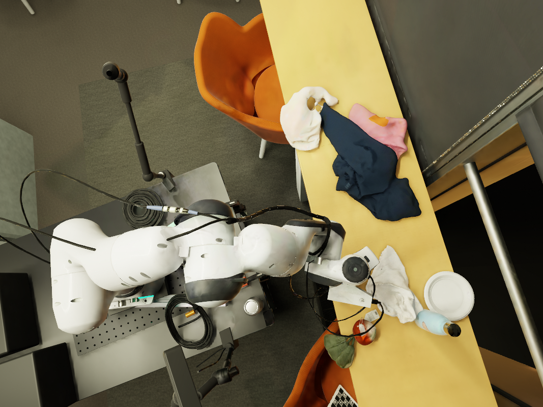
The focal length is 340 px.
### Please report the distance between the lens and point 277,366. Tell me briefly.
Somewhere near 1.9 meters.

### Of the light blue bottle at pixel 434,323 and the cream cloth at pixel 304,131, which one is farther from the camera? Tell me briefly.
Farther: the cream cloth

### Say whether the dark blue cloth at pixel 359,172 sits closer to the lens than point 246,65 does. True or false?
True.

